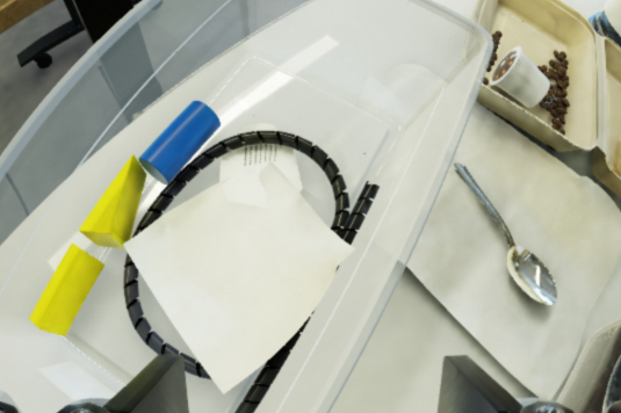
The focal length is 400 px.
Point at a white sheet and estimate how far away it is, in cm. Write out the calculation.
Location: (275, 265)
Edges: (170, 321), (315, 212)
Span in the image = √((315 - 170)² + (321 - 212)²) = 181 px
Real span ≈ 12.2 cm
Distance from the camera = focal length · real span / span in the image = 400 · 12.2 / 181 = 27.0 cm
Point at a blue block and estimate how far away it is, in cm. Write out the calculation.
Location: (202, 127)
Edges: (150, 175), (210, 107)
Span in the image = √((210 - 150)² + (175 - 107)²) = 91 px
Real span ≈ 6.4 cm
Distance from the camera = focal length · real span / span in the image = 400 · 6.4 / 91 = 28.1 cm
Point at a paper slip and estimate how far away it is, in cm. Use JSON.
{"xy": [242, 158], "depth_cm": 28.9}
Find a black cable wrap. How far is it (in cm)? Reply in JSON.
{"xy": [331, 173], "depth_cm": 28.3}
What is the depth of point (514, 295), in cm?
29.1
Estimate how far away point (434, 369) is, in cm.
27.1
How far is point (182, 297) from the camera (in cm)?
25.6
